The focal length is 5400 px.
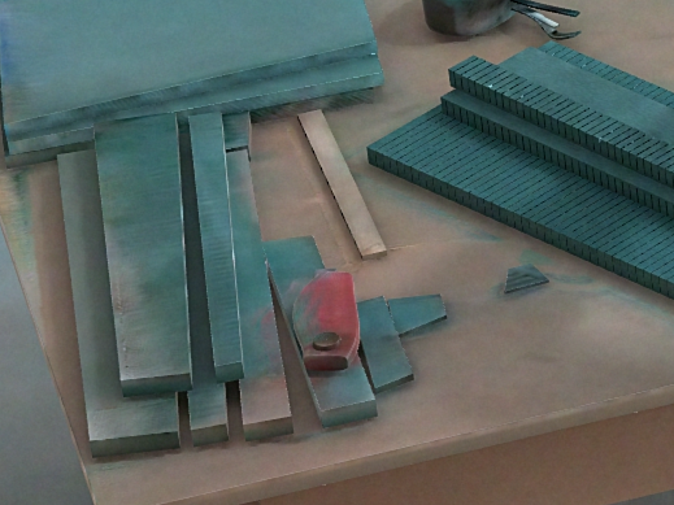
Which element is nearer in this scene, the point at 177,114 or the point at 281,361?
the point at 281,361

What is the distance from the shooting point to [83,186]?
4376mm

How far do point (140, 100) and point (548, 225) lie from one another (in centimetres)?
40.7

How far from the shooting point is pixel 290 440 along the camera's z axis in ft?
13.298

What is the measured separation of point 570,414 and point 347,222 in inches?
13.24

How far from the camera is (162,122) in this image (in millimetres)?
4414

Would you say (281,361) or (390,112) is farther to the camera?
(390,112)

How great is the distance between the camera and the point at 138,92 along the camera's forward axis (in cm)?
445.2

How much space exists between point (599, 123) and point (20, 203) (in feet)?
1.581

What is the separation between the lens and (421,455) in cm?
403.3

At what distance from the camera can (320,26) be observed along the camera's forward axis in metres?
4.508

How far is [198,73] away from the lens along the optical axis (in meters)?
4.467

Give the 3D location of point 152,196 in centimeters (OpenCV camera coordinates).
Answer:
(-14.7, -4.5, 431.7)

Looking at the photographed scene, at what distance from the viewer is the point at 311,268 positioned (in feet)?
13.865

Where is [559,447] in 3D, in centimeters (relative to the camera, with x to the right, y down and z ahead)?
(17.0, 14.9, 412.0)

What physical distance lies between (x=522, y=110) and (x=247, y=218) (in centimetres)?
24.0
